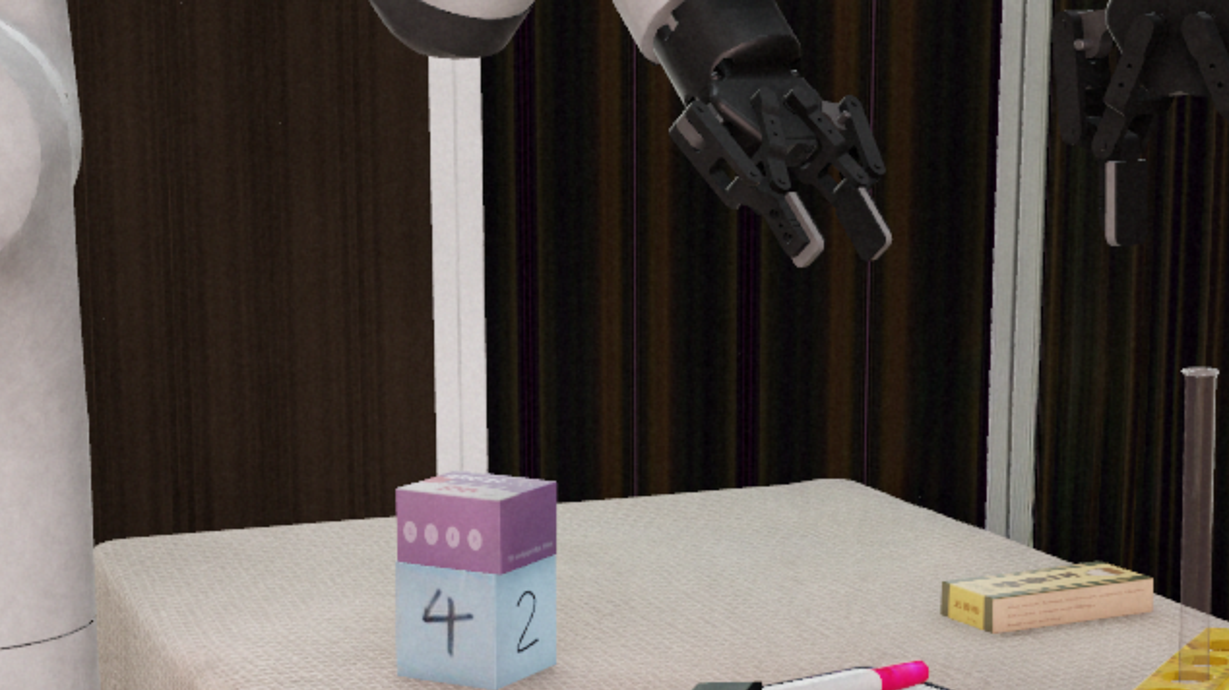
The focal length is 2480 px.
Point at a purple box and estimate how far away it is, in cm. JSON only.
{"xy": [512, 522], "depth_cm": 143.0}
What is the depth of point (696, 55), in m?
1.40
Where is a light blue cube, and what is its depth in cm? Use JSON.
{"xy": [501, 623], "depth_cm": 143.4}
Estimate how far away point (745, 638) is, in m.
1.55
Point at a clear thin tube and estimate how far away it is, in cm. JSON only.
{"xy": [1195, 440], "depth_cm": 109.7}
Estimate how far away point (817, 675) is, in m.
1.44
